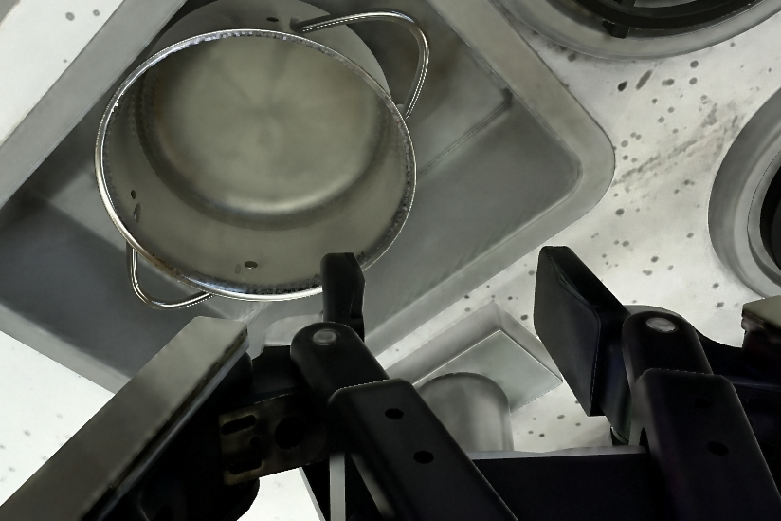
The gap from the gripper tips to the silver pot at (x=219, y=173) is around 8 inches.
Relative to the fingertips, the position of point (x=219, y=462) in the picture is lower.
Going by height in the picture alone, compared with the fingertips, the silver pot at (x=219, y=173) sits higher.
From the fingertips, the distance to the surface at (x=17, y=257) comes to 10 inches.
